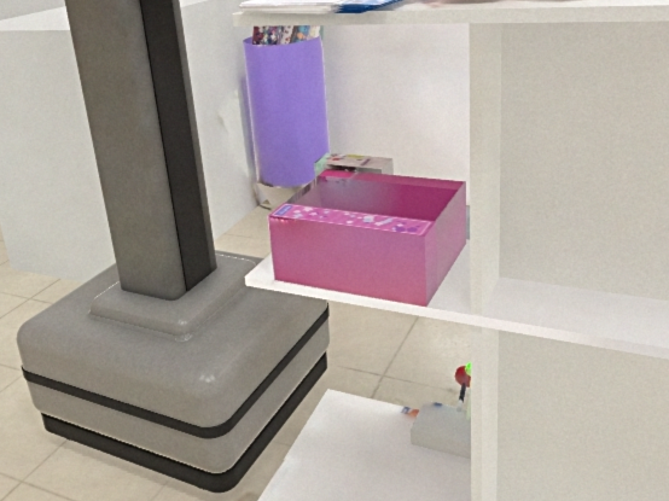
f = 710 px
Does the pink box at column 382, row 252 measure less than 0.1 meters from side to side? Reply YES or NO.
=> NO
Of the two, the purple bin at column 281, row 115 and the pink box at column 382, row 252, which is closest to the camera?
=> pink box
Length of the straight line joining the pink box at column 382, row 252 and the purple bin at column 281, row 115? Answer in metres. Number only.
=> 1.60
